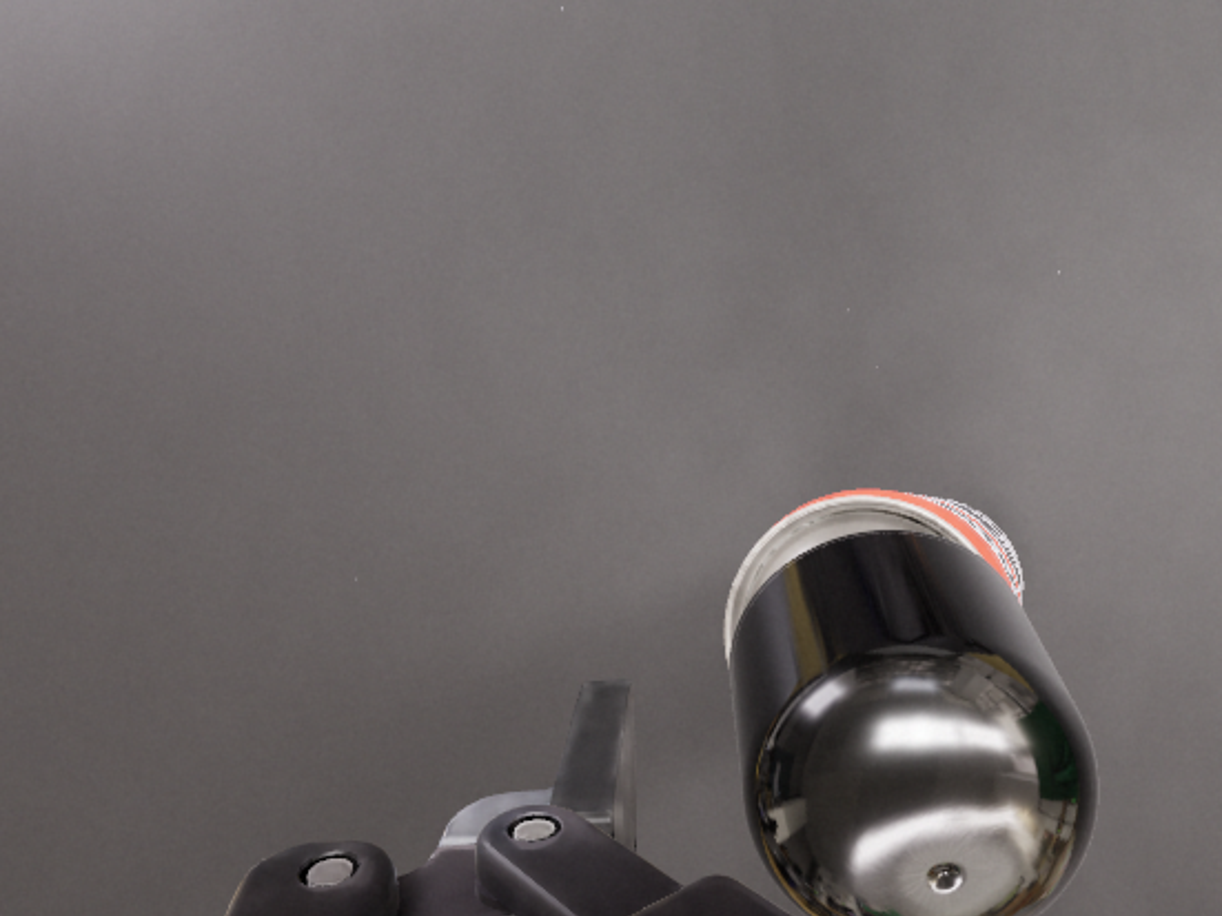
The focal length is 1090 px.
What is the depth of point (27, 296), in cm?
43.4
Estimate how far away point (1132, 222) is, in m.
0.310
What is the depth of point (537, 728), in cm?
36.7
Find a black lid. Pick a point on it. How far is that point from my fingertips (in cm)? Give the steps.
Where the fingertips would meet: pixel (919, 697), depth ≈ 16.6 cm
Black lid: pixel (899, 686), depth ≈ 14.6 cm
Forward = object depth − fingertip depth = 14.6 − 16.6 = -2.0 cm
Right of the fingertips ≈ -0.7 cm
Down from the fingertips ≈ -0.5 cm
Straight-line distance = √(forward² + right² + down²) = √((-2.0)² + (-0.7)² + (-0.5)²) = 2.2 cm
